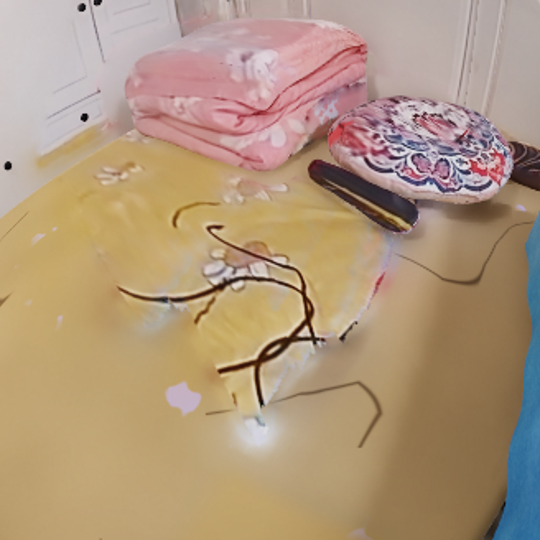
Estimate depth: the folded pink quilt near (190,86). Tell me briefly.
I'd estimate 0.783m.
i need the depth for the round patterned cushion near (397,140)
Tell me briefly.
0.564m or so.
Which is further into the scene, the point at (392,117) or the point at (321,130)? Tell me briefly.
I think the point at (321,130).
Please estimate how far the point at (274,114) lies from the round patterned cushion near (397,140). Tell me briefly.
0.314m or so.
Estimate the camera's range to the point at (267,22). Tell me briefly.
The point at (267,22) sits about 0.829m away.
Between the point at (343,122) and the folded pink quilt near (190,86), what's the distance? Tell me briefly.
Just about 0.419m.
